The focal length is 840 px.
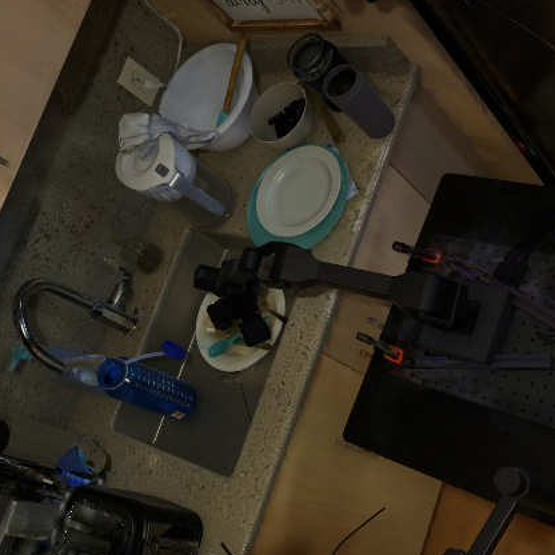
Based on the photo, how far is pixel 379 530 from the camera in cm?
210.4

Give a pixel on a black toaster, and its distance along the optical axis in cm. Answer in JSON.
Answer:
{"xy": [100, 546], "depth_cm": 176.1}

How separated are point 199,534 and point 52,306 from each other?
0.636 m

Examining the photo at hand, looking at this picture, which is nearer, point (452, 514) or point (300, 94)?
point (300, 94)

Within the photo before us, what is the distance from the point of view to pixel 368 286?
4.955ft

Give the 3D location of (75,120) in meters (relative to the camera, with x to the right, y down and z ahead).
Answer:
(-0.469, -0.364, 1.929)

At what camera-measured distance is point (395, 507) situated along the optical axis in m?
2.150

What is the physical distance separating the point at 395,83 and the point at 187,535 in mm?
1056

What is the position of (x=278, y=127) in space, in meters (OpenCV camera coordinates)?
(0.002, -0.354, 1.972)

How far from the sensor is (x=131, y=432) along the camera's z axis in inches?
80.32

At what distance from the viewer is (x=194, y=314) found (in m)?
2.142

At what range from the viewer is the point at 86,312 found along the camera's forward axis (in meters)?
2.044

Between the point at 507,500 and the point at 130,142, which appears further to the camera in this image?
the point at 130,142

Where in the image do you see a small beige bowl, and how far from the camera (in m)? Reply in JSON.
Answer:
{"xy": [262, 107], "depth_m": 1.984}

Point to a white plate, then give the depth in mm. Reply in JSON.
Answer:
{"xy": [310, 190], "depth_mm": 1876}

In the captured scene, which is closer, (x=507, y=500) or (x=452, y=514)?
(x=507, y=500)

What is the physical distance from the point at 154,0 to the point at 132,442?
3.420ft

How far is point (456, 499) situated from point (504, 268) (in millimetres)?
1014

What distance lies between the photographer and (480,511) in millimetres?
2354

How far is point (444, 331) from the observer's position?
1.585 m
